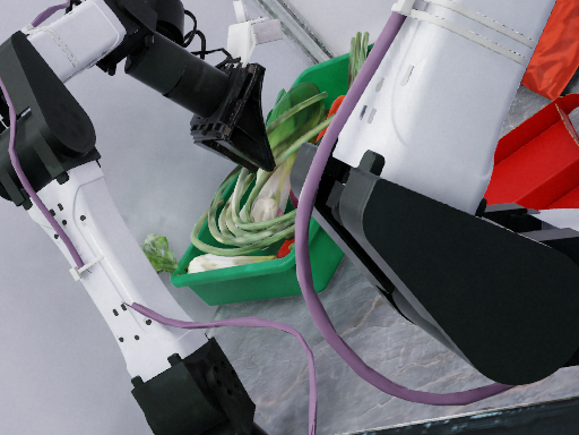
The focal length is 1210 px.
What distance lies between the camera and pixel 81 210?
105.1 cm

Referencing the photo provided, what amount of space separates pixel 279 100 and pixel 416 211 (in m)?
1.054

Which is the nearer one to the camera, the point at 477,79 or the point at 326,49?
the point at 477,79

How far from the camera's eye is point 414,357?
1101 mm

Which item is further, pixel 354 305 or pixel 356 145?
pixel 354 305

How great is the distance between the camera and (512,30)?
509 mm

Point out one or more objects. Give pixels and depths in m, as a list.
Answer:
- green basket [219,280]: 1.362 m

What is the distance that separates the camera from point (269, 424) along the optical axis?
1192 millimetres

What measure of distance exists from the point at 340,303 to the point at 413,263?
2.507ft

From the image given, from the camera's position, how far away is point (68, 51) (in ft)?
3.788

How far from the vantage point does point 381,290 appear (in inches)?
23.07

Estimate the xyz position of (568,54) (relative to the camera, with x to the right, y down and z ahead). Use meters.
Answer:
(0.285, -0.166, 1.243)

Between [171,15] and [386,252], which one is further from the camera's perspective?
[171,15]

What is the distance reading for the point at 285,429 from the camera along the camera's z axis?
116.5cm

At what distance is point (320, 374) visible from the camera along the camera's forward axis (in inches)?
46.87

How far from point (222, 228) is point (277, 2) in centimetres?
44.1

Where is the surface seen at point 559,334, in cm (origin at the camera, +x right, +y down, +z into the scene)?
(11.8, 5.1, 52.9)

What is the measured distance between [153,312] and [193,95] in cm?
35.4
